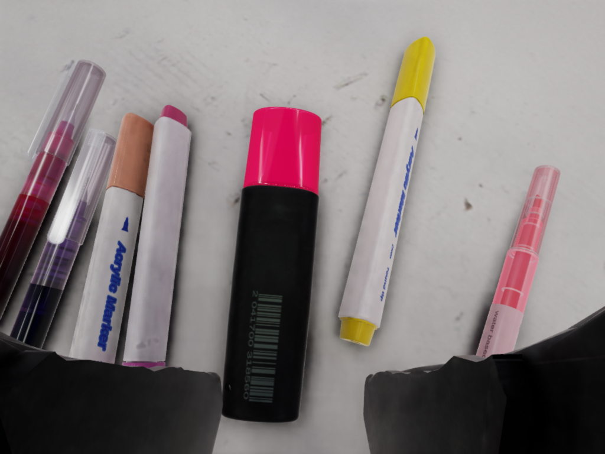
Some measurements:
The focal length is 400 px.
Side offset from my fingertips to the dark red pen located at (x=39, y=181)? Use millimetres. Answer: left by 92 millimetres
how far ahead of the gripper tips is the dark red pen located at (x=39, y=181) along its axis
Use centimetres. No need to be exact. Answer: 6 centimetres
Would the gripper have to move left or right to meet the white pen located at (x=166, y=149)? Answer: left
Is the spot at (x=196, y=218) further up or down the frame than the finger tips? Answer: up
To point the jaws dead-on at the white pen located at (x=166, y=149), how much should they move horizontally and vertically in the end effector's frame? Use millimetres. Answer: left by 47 millimetres and up by 39 millimetres
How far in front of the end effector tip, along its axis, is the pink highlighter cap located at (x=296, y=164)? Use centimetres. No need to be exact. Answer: 6 centimetres
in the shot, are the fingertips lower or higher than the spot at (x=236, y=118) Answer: lower
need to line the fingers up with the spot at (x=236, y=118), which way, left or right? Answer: left
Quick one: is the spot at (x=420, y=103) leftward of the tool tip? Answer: no
